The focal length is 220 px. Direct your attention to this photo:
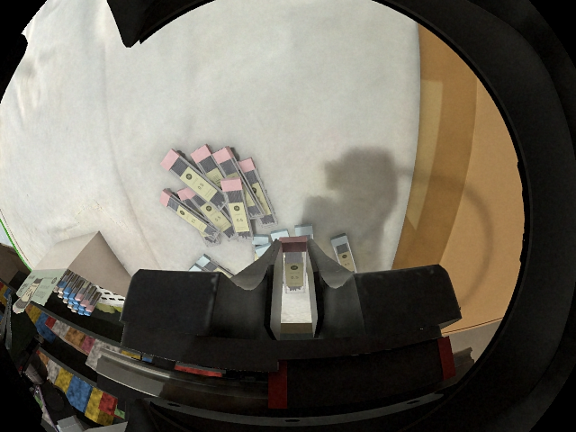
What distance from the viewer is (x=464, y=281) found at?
155 mm

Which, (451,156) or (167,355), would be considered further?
(451,156)

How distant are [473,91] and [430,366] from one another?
155 mm

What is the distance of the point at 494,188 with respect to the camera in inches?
4.45

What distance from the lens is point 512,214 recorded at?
0.389 ft

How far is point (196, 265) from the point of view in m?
0.254

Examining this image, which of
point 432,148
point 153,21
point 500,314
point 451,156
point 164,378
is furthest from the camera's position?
point 500,314

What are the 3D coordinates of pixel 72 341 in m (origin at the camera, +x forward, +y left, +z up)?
(0.771, 1.372, -0.799)

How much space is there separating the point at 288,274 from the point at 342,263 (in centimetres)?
10.7

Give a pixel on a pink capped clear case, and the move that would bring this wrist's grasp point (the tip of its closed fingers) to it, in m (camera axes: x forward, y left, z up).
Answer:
(231, 162), offset (0.036, 0.051, 0.060)

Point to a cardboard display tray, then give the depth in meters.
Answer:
(104, 274), 0.231 meters

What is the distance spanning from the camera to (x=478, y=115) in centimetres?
9.4

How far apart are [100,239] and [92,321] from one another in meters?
1.689

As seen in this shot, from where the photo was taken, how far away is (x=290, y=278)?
6.85 inches

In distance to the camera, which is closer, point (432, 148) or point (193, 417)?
point (193, 417)

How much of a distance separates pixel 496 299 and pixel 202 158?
1.154ft

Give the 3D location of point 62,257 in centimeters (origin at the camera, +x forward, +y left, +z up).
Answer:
(19.6, 31.9, -5.9)

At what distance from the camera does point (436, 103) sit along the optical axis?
13.7 cm

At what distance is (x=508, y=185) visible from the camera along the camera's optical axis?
4.30 inches
